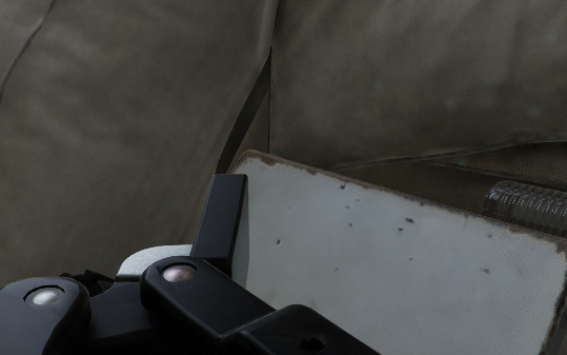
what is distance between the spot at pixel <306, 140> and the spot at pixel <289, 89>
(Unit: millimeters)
55 mm
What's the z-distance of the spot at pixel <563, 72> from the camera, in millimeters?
629 mm
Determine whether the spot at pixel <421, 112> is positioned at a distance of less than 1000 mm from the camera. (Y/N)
Y
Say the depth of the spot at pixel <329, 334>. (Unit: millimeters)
92 mm
